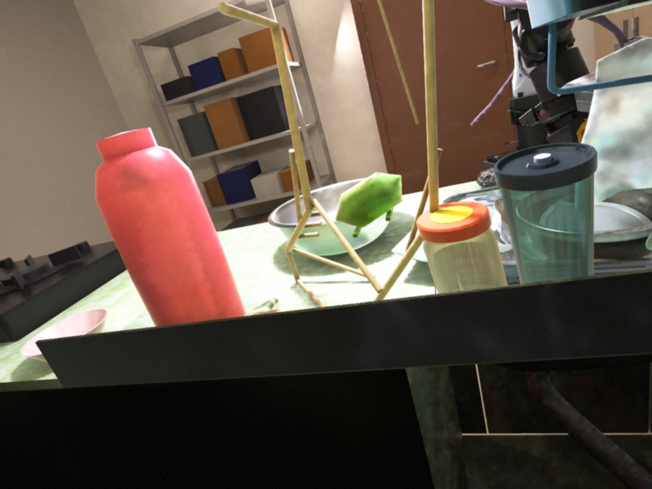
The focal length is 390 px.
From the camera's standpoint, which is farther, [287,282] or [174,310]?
[287,282]

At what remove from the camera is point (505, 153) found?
91.3 centimetres

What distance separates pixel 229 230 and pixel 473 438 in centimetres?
90.9

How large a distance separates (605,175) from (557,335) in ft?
0.560

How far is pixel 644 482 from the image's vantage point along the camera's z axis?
0.575 metres

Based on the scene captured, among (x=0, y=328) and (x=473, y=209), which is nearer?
(x=473, y=209)

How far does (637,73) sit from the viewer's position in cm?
33.9

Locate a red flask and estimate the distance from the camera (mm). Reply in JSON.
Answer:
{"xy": [137, 182], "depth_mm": 439}

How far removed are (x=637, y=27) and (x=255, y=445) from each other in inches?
87.39

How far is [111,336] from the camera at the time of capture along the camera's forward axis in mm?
469

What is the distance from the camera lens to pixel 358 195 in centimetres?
33.8

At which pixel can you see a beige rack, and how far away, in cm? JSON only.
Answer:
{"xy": [230, 11], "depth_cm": 30.0}

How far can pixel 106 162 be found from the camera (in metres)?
0.456

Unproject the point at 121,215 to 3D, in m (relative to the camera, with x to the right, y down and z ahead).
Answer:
(-0.237, -0.033, 0.448)

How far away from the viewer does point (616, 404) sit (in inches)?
38.11

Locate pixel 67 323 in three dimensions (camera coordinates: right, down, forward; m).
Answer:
(-0.443, 0.136, 0.661)

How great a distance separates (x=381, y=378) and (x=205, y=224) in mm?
283

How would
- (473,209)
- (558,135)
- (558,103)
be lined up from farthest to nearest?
(558,135)
(558,103)
(473,209)

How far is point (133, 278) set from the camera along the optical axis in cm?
48.8

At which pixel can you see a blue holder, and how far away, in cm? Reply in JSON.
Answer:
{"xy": [550, 11], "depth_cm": 27.9}
